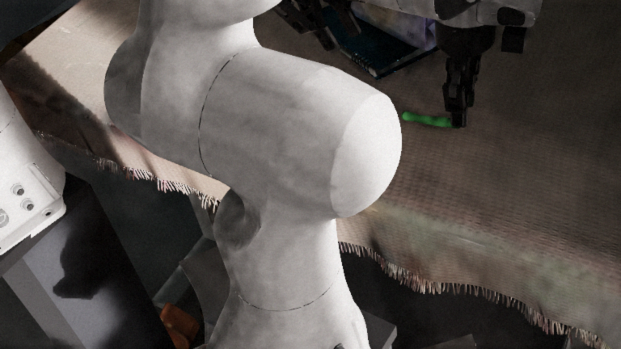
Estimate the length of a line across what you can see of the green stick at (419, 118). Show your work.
True size: about 6.2 cm
Edges: (401, 115), (443, 122)
Apparent size = sqrt((443 - 401)^2 + (122 - 115)^2) = 43 px
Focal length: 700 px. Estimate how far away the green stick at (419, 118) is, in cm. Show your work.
Depth = focal length * true size / apparent size = 700 * 6.2 / 43 = 100.9 cm
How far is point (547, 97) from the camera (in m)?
1.02
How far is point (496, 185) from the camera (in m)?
0.92
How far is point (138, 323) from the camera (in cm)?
123.9
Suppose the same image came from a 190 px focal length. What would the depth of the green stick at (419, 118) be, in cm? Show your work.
Depth = focal length * true size / apparent size = 190 * 6.2 / 43 = 27.4 cm
